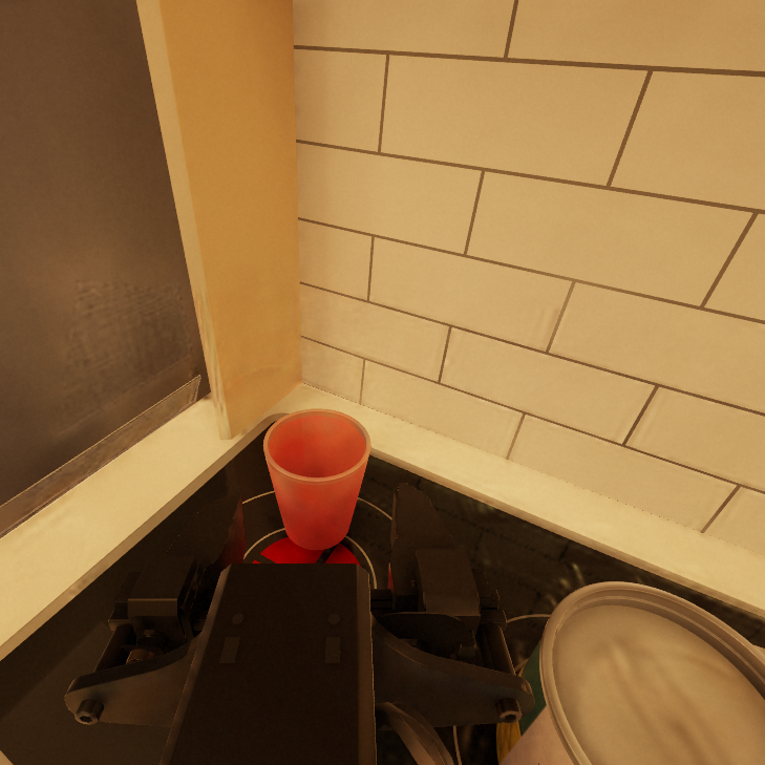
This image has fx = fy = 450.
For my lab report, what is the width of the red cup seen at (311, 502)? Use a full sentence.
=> Edge to edge, the red cup seen at (311, 502) spans 3.9 cm.
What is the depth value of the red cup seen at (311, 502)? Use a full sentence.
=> The red cup seen at (311, 502) lies at roughly 17.5 cm from the camera.
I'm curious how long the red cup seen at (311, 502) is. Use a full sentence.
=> The estimate for the length of the red cup seen at (311, 502) is 6.1 cm.
